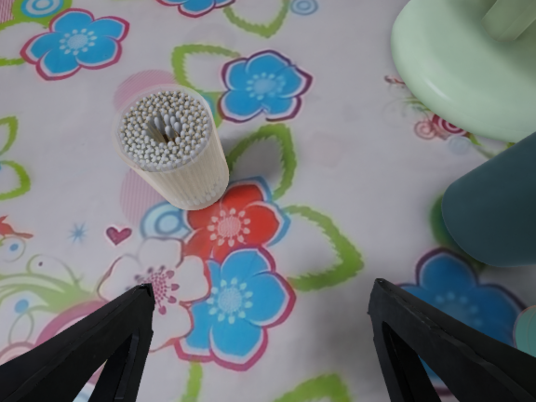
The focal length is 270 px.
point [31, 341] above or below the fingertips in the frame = Below
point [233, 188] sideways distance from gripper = Left by 0.020 m
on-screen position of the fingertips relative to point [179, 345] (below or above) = Above
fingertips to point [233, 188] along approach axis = 0.119 m
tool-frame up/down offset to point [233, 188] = Down by 0.011 m
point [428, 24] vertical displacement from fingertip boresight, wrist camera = Up by 0.105 m
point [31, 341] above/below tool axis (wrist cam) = Down by 0.086 m
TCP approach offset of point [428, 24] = 0.206 m
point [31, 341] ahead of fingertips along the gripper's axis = 0.045 m
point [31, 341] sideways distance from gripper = Left by 0.147 m
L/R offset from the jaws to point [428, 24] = Right by 0.147 m
